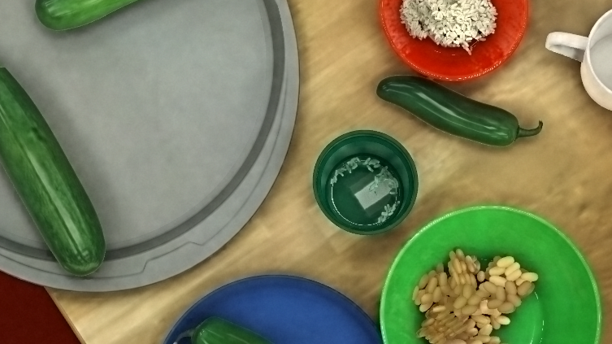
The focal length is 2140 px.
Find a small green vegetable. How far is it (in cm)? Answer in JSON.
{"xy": [499, 131], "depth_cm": 158.5}
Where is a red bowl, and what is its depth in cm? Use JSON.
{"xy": [500, 46], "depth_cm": 159.8}
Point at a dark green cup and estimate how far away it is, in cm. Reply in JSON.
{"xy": [360, 198], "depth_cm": 160.8}
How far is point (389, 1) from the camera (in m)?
1.597
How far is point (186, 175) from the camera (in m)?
1.618
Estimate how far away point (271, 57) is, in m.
1.631
